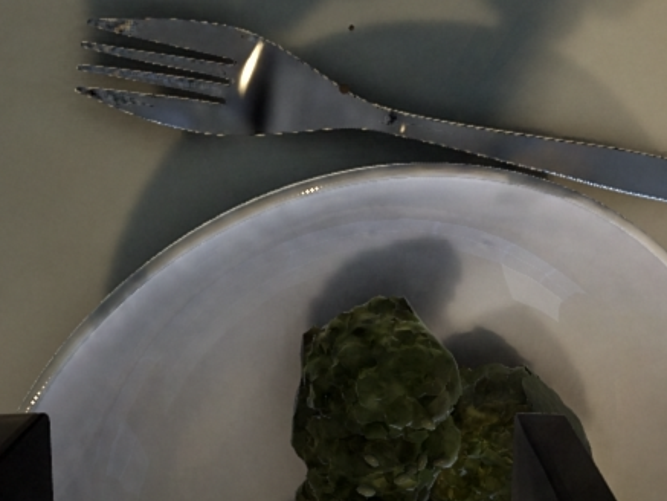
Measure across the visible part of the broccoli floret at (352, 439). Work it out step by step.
True size ≈ 4.2 cm
Opposite edges: (290, 439), (460, 439)
Apparent size = 460 − 290 = 170 px
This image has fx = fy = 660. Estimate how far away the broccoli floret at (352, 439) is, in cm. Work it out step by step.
Depth = focal length × true size / apparent size = 660 × 4.2 / 170 = 16.3 cm
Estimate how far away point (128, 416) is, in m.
0.166
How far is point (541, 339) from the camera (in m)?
0.193
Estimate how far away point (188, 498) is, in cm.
18.1
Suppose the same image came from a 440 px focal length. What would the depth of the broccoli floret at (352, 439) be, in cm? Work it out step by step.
Depth = focal length × true size / apparent size = 440 × 4.2 / 170 = 10.9 cm
